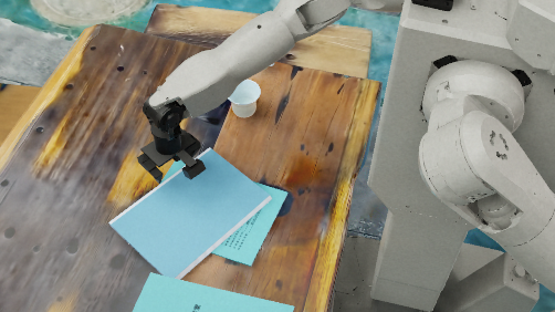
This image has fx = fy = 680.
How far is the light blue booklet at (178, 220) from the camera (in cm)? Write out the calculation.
True span ≈ 29.8 cm
Edge pixels: (140, 254), (237, 169)
Apparent span = √((237 − 140)² + (254 − 169)²) = 129 px
Depth = focal length × true span / apparent span = 680 × 29.8 / 129 = 157.1 cm
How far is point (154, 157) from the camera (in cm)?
151.3
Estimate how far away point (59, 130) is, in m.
1.678
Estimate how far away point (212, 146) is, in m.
1.719
